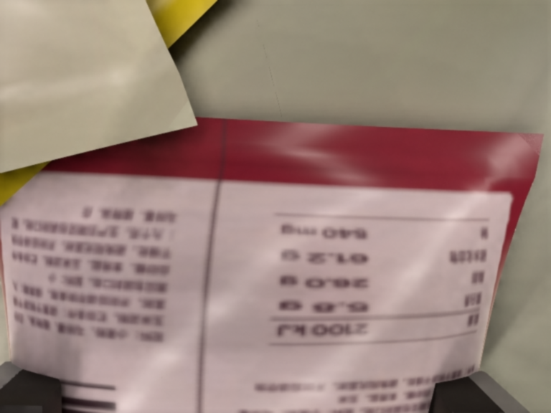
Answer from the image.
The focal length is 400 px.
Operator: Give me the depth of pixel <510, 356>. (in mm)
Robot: 97 millimeters
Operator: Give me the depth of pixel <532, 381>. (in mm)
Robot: 99 millimeters
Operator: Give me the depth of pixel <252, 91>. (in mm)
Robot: 82 millimeters
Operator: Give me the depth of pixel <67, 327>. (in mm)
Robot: 73 millimeters
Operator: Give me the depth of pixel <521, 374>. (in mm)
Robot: 99 millimeters
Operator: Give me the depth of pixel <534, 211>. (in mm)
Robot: 90 millimeters
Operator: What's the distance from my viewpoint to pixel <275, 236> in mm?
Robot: 73 millimeters
